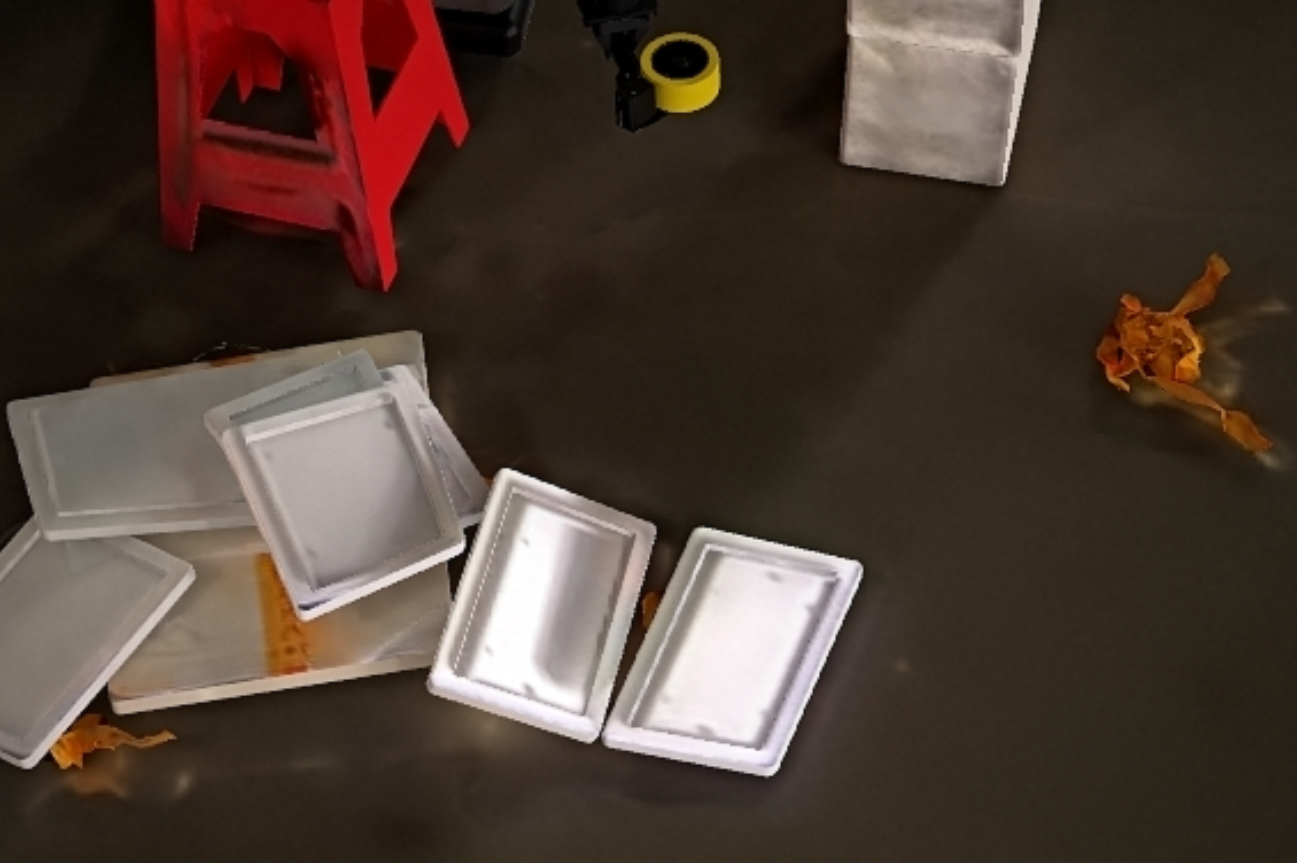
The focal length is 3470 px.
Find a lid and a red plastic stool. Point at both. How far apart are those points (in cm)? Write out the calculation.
Lid: pixel (391, 506), depth ≈ 430.2 cm
Red plastic stool: pixel (324, 180), depth ≈ 456.2 cm
Offset across the image ≈ 45.2 cm
Depth offset = 456.2 − 430.2 = 26.0 cm
Total distance = √(offset across the image² + depth offset²) = √(45.2² + 26.0²) = 52.1 cm
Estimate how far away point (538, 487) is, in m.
4.372
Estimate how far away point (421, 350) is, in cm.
456.5
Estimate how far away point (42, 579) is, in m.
4.349
